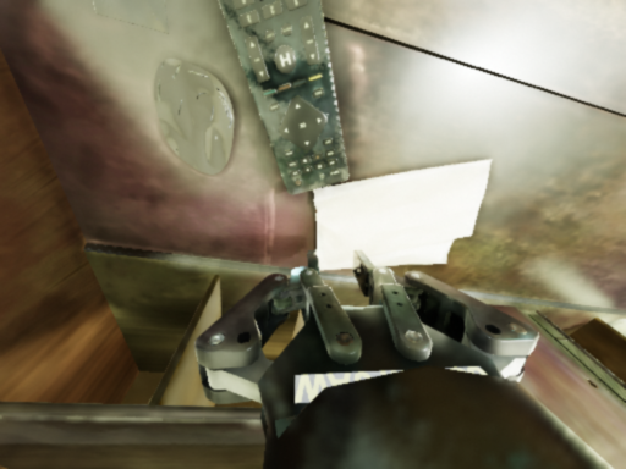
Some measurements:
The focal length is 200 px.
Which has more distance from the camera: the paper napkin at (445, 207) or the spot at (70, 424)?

the paper napkin at (445, 207)

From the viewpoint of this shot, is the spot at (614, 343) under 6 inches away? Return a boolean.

false

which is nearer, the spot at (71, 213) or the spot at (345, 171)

the spot at (345, 171)

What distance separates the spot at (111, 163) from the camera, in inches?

6.9 inches

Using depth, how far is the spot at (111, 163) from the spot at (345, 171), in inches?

7.9 inches

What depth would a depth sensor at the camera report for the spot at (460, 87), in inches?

6.3 inches

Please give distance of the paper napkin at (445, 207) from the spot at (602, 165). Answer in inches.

6.1 inches

